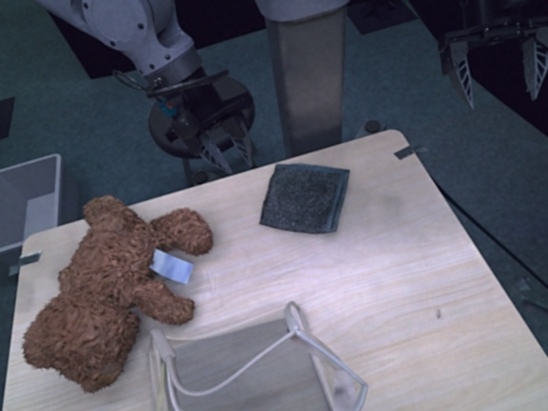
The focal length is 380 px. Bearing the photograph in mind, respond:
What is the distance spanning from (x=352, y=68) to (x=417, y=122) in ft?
1.491

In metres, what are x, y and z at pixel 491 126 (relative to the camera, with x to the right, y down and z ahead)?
(0.888, -0.322, 1.545)

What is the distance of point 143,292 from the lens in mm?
579

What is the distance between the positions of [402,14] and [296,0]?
1774 mm

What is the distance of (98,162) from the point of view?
170.7 centimetres

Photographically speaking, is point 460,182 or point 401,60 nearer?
point 460,182

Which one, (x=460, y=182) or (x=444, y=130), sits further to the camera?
(x=444, y=130)

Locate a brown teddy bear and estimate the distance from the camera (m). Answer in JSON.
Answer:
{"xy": [119, 278], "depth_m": 0.574}

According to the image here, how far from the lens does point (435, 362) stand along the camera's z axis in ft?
1.794

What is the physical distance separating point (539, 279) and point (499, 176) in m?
0.574

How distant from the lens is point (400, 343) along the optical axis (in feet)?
1.859

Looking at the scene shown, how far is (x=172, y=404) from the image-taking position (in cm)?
42.9

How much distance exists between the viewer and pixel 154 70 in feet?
1.531

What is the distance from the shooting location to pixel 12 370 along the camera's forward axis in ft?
2.023

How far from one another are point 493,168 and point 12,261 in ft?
5.968

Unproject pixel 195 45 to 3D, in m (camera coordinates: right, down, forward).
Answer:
(-0.428, -0.871, 2.064)

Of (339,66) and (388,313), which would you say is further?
(339,66)

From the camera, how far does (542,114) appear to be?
1.458m

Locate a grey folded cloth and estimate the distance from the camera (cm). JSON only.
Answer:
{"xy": [288, 210], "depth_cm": 71.2}
